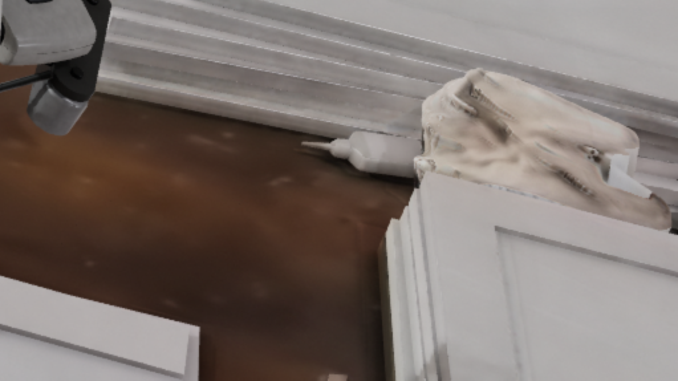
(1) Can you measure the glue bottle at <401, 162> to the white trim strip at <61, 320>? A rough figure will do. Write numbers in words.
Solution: Forty centimetres.
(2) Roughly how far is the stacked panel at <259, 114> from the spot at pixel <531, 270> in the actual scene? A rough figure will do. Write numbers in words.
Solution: Thirty centimetres.
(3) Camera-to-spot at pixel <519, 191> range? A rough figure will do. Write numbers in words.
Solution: One hundred eighty-seven centimetres.
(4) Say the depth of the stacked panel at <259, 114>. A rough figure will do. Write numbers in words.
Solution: One hundred ninety-five centimetres.
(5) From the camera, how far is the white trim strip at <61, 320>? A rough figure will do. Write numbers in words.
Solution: One hundred sixty-five centimetres.
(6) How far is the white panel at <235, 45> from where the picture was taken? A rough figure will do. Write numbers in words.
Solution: One hundred ninety-two centimetres.
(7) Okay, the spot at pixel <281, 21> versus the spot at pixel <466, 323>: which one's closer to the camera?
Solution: The spot at pixel <466, 323>.
